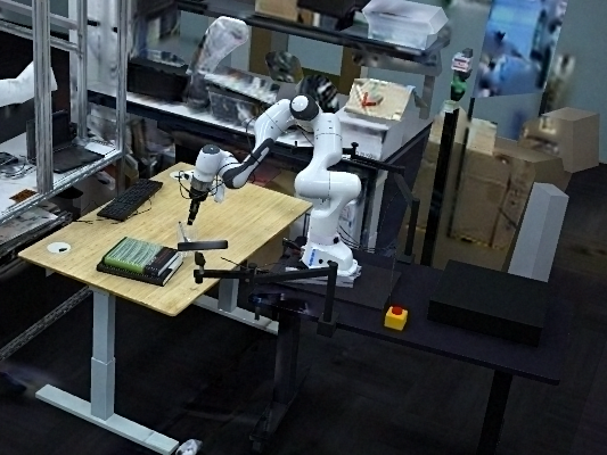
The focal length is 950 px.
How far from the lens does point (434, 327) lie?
3.543 m

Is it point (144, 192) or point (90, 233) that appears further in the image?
point (144, 192)

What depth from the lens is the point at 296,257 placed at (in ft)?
12.802

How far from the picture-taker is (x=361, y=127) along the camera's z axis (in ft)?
15.198

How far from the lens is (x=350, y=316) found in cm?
355.4

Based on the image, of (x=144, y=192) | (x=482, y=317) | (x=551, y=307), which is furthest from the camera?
(x=144, y=192)

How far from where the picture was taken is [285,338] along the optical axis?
3.944 m

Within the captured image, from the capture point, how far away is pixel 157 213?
424.0 cm

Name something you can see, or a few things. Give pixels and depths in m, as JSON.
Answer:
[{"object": "flat black box", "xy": [519, 307], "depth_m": 3.549}, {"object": "black keyboard", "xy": [129, 200], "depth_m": 4.271}]

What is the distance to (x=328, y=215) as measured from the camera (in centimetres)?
363.6

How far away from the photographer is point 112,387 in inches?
155.89

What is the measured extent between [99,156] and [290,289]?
1.514 meters

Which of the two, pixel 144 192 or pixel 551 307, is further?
pixel 144 192

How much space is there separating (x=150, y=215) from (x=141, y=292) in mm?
664

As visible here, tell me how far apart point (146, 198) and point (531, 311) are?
1812 millimetres

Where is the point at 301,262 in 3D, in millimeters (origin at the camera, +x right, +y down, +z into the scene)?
(-9, 138, 3758)

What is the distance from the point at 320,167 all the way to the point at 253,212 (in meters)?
0.828

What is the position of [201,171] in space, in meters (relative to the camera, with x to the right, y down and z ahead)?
(-0.406, -0.223, 3.744)
